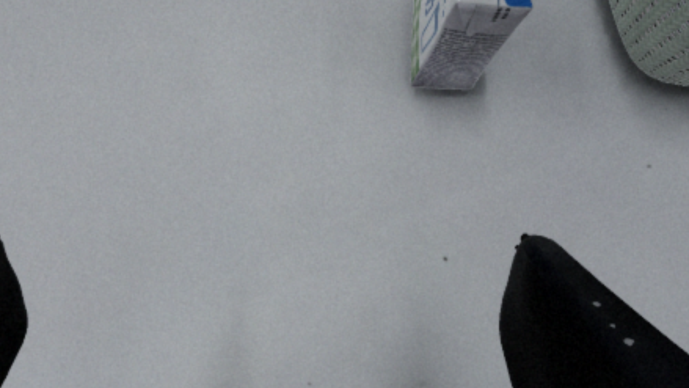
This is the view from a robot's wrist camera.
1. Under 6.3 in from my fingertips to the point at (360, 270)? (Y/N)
N
